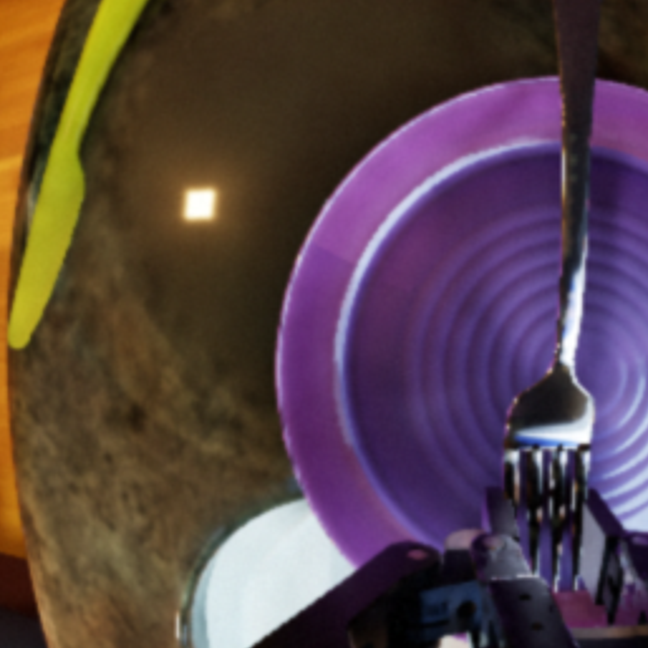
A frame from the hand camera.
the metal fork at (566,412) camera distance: 13.7 centimeters
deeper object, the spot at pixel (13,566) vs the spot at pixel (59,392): the spot at pixel (13,566)
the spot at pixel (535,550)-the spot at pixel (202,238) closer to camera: the spot at pixel (535,550)
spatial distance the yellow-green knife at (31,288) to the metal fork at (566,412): 20.2 centimeters
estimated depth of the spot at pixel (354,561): 14.7 centimeters
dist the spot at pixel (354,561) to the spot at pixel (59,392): 13.5 centimeters
